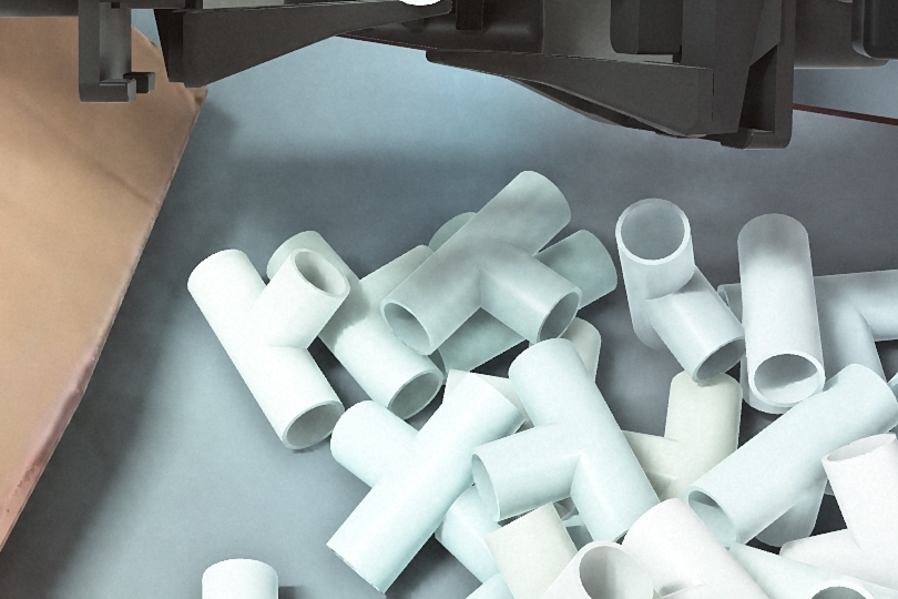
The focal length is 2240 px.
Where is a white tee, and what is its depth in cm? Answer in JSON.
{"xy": [416, 467], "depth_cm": 71.5}
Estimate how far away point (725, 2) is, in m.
0.65
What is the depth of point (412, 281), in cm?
74.9
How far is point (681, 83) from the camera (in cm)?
65.1
